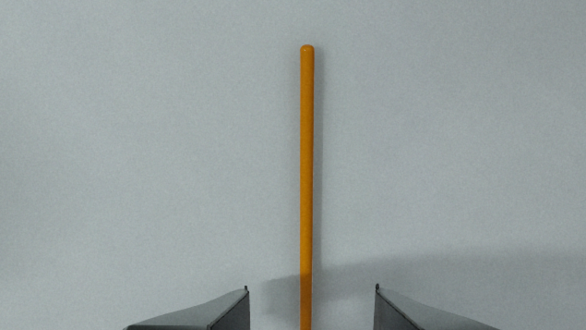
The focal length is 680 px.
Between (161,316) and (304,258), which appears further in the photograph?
(304,258)

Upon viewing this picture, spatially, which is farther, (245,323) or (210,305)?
(245,323)

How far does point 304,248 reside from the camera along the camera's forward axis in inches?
8.52

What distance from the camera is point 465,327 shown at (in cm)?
14.8

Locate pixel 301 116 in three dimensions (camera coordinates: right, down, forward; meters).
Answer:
(0.002, -0.014, 0.199)

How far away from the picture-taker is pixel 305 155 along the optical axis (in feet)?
0.666

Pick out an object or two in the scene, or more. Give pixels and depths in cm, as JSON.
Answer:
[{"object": "orange stick", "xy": [306, 157], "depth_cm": 20.3}]

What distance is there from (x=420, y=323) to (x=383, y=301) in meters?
0.041

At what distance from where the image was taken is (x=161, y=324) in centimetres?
14.8

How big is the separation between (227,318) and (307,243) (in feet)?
0.172

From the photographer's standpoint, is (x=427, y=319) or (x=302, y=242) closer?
(x=427, y=319)

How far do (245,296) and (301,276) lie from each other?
0.085 feet

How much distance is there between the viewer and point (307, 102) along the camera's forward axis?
0.196 m

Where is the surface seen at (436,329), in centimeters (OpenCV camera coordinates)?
(3.0, 3.5, 14.5)

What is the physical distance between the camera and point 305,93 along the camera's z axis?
19.5cm

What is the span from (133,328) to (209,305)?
3.5 centimetres

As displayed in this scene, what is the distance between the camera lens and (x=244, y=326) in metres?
0.199

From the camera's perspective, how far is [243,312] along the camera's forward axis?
0.645ft
